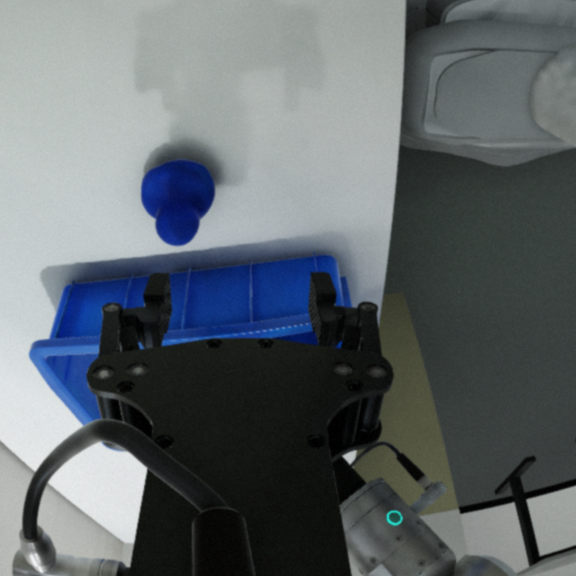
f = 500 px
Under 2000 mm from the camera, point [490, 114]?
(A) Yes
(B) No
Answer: (A) Yes
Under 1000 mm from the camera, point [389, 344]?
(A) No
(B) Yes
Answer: (A) No
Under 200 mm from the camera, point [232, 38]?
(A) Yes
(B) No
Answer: (B) No
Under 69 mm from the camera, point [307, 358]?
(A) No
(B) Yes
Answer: (A) No
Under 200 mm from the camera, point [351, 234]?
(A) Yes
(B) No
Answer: (B) No
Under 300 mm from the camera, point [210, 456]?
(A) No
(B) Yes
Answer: (B) Yes
